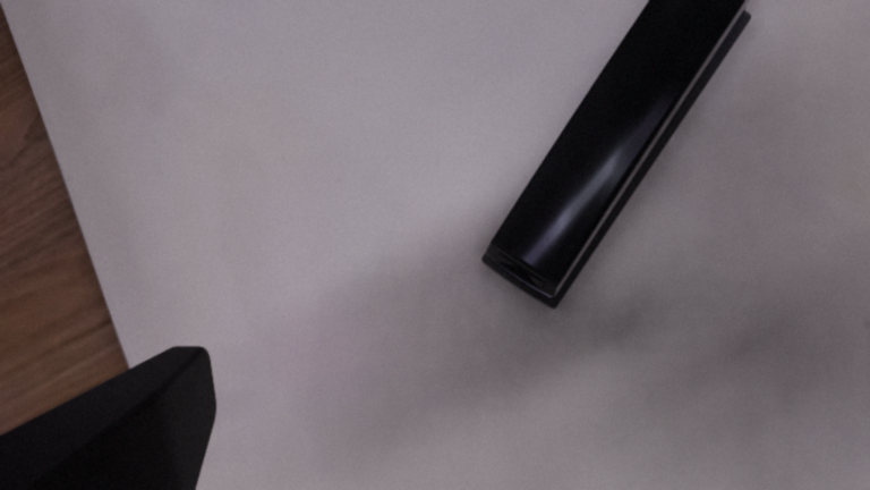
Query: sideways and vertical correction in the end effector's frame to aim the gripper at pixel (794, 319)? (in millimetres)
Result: 129 millimetres right / 80 millimetres down
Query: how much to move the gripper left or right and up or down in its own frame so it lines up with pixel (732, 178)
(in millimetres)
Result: 110 millimetres right / 32 millimetres down
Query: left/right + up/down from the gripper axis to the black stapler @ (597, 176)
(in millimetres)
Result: 45 millimetres right / 21 millimetres down
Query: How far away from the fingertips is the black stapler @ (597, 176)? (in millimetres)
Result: 174 millimetres
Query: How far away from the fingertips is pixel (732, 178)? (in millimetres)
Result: 232 millimetres
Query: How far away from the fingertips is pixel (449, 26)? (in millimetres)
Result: 261 millimetres
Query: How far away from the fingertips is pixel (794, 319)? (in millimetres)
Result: 226 millimetres
